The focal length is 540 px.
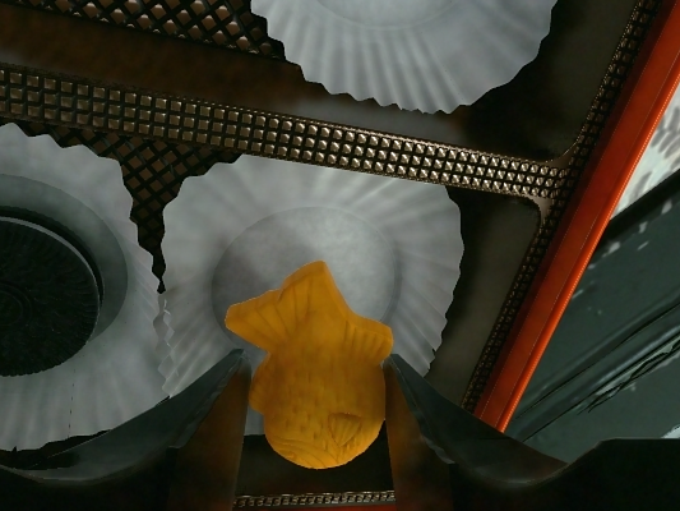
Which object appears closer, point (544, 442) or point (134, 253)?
point (134, 253)

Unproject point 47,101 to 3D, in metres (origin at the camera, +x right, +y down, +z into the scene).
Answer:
(-0.048, -0.025, 0.090)

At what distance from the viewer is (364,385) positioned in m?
0.135

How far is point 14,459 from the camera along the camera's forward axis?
14.2 cm

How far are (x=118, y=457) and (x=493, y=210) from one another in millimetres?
105

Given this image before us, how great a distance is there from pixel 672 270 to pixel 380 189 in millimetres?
132

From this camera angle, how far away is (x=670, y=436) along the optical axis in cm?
25.8

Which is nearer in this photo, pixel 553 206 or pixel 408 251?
pixel 553 206

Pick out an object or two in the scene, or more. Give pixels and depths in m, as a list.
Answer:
- orange rimmed cookie box (556, 289): 0.123 m

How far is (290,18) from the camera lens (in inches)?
4.73

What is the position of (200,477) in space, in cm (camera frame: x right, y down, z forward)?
(-2.4, 3.9, 9.5)

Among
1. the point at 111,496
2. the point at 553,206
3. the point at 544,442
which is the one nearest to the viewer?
the point at 111,496

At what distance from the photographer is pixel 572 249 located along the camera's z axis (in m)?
0.120

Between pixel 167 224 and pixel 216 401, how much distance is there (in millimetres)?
53

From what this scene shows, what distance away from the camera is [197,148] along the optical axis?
0.146 m

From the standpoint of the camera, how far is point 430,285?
16.1 centimetres

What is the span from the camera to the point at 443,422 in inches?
3.68

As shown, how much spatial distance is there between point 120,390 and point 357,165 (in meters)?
0.102
